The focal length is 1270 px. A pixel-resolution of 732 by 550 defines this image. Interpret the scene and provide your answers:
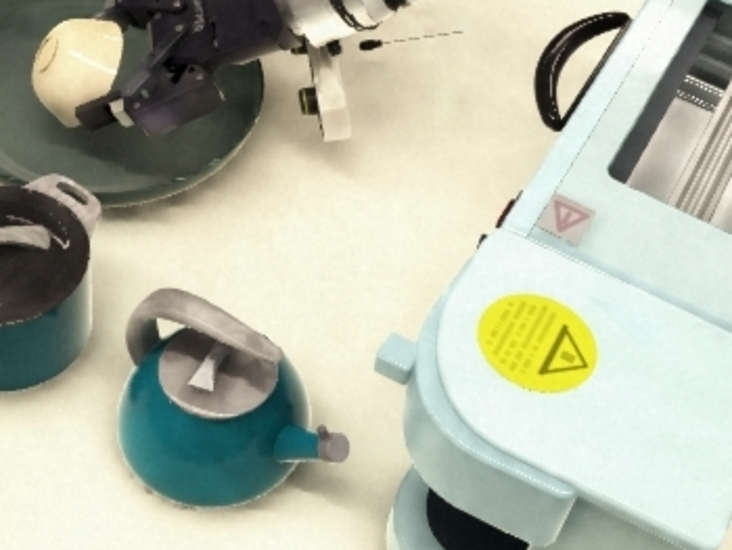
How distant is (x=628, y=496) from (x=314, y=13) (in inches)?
16.57

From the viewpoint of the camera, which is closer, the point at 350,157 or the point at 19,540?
the point at 19,540

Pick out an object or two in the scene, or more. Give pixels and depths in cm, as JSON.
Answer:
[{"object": "light blue toaster oven", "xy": [519, 373], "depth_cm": 64.4}, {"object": "teal kettle", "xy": [203, 471], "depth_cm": 77.5}, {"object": "small cream bowl", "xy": [90, 44], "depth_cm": 90.4}]

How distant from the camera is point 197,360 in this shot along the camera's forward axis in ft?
2.548

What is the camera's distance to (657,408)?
0.637 meters

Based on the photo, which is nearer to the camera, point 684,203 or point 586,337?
point 586,337

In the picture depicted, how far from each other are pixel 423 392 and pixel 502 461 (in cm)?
5.4

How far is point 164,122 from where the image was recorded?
0.887m

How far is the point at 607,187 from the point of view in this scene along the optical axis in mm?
742

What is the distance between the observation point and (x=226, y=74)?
1.038 metres

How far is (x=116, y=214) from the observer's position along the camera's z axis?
945 millimetres

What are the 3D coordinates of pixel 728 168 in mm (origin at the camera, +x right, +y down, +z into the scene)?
(227, -67, 786)

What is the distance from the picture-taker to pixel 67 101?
91.0 cm

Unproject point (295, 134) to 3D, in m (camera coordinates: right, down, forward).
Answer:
(-0.055, -0.111, 1.018)

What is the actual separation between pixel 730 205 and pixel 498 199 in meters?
0.196

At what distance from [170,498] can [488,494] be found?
9.69 inches

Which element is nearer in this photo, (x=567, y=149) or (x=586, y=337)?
(x=586, y=337)

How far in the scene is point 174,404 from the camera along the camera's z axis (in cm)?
76.6
